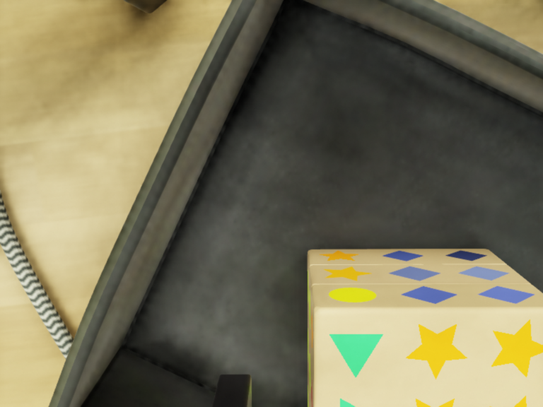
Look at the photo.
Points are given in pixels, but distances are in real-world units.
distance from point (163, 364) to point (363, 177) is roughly 90 millimeters
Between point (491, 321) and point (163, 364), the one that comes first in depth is point (491, 321).
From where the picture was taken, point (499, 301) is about 149 millimeters away.
